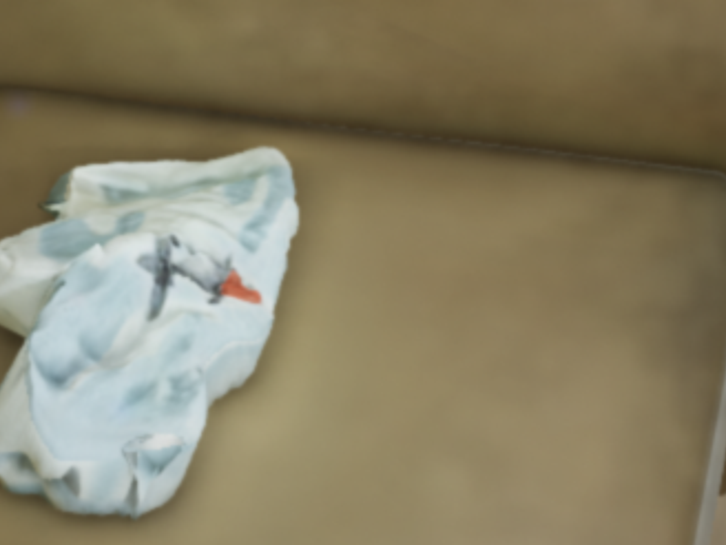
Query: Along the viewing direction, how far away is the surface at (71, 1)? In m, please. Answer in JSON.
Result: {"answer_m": 2.74}
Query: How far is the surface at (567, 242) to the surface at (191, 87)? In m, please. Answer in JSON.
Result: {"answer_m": 0.26}
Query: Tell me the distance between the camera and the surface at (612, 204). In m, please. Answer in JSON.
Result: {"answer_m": 2.72}
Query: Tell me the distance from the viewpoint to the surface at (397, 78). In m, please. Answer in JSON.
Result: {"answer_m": 2.74}
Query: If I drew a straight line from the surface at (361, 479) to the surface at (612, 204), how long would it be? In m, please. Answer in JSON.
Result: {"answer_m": 0.25}
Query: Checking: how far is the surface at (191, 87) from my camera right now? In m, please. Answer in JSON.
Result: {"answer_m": 2.78}
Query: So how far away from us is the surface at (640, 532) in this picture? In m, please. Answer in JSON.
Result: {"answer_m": 2.57}
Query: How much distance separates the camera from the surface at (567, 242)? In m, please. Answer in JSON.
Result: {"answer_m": 2.70}
